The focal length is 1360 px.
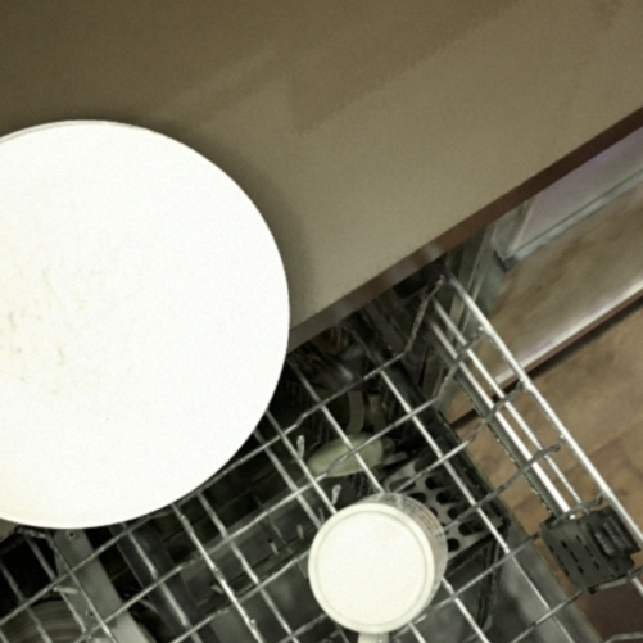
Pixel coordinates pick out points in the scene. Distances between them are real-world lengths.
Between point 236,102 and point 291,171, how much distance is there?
4.9 centimetres

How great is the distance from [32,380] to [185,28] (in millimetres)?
208

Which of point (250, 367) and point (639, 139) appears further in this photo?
point (639, 139)

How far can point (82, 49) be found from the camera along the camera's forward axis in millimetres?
721

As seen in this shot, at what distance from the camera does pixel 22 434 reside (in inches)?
25.43

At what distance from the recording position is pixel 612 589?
1.54m

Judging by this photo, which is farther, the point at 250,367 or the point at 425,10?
the point at 425,10

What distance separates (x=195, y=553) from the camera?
1345 millimetres

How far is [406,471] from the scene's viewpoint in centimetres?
117.7

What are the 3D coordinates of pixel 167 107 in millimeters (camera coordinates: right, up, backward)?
(-81, 112, -711)

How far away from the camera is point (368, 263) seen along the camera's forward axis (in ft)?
2.26

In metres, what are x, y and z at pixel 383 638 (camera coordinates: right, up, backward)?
(0.042, -0.218, -0.937)

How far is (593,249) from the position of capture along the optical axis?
1.10 meters

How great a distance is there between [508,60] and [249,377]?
0.22 m

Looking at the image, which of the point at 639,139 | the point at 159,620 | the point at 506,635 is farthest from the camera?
the point at 506,635

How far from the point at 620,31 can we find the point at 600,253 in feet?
1.42

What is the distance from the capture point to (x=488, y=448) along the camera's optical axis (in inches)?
62.40
